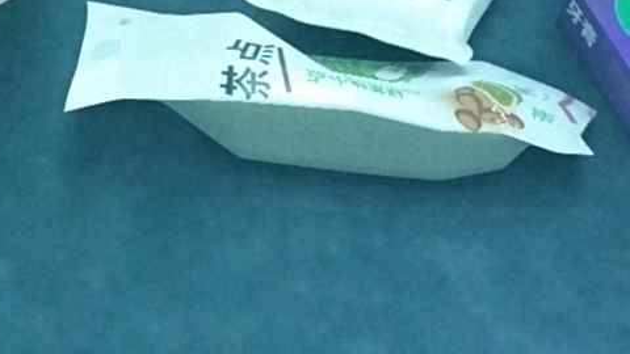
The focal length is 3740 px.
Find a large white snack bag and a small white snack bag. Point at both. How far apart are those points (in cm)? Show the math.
Large white snack bag: at (347, 96), depth ~ 132.2 cm
Small white snack bag: at (428, 8), depth ~ 138.3 cm
Offset across the image ~ 4.4 cm
Depth offset = 138.3 - 132.2 = 6.1 cm
Straight-line distance = sqrt(offset across the image**2 + depth offset**2) = sqrt(4.4**2 + 6.1**2) = 7.5 cm
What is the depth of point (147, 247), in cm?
134.5
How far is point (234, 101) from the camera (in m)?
1.32
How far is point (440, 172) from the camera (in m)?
1.34
